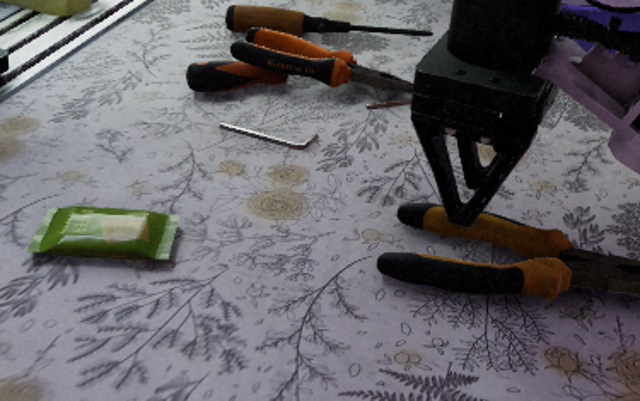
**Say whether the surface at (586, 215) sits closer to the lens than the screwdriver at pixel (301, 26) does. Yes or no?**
yes

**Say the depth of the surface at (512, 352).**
50.1 cm

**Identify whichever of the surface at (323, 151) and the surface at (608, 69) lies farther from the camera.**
the surface at (323, 151)

